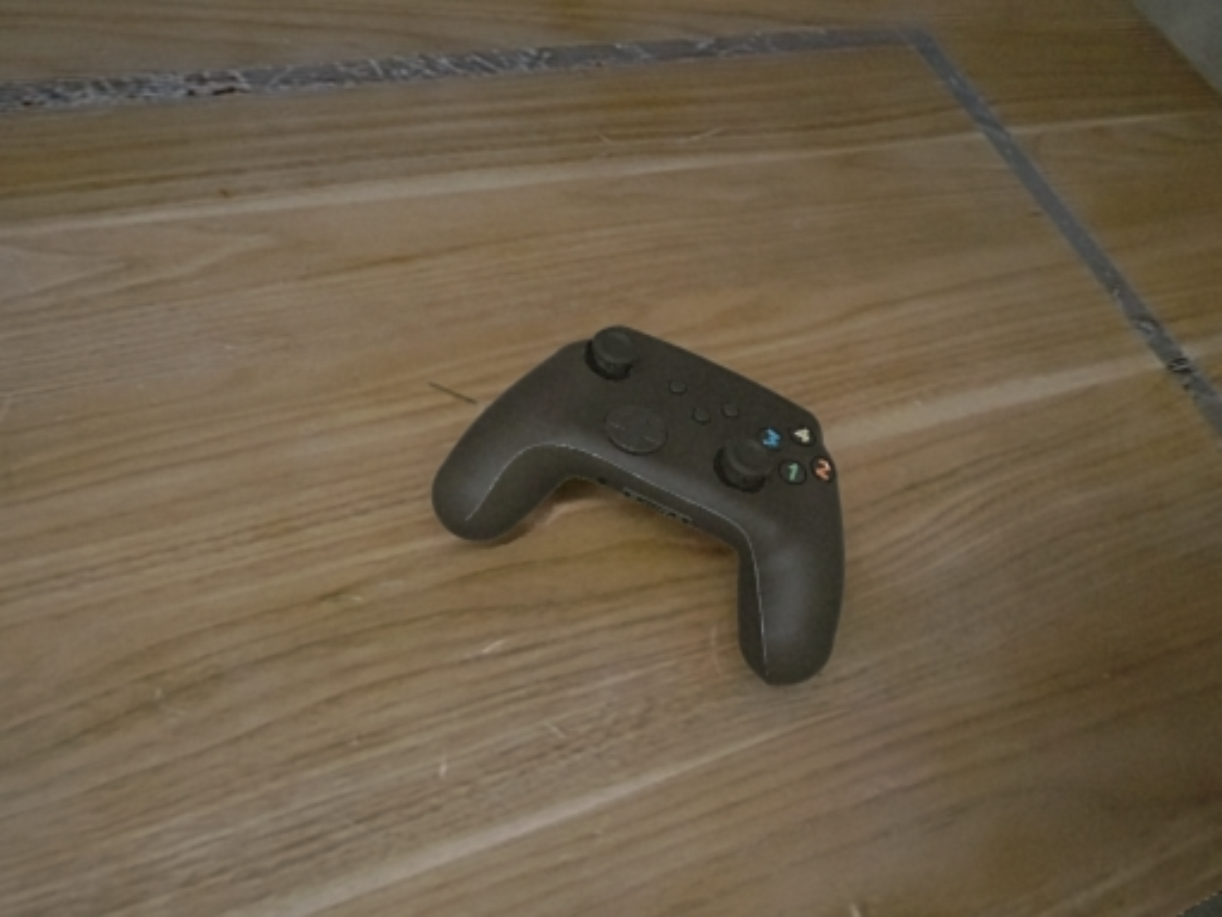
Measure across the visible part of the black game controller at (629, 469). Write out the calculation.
Actual span ~ 14.1 cm
Opposite edges: (490, 403), (844, 572)
Apparent span = sqrt((844 - 490)**2 + (572 - 403)**2) = 392 px
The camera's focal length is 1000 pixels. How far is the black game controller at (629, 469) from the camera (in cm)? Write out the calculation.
Depth = focal length * actual span / apparent span = 1000 * 14.1 / 392 = 36.0 cm
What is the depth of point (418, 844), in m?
0.314
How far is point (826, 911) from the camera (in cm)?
33.3
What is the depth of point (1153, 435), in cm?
49.7
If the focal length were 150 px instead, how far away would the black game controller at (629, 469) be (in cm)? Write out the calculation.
Depth = focal length * actual span / apparent span = 150 * 14.1 / 392 = 5.4 cm
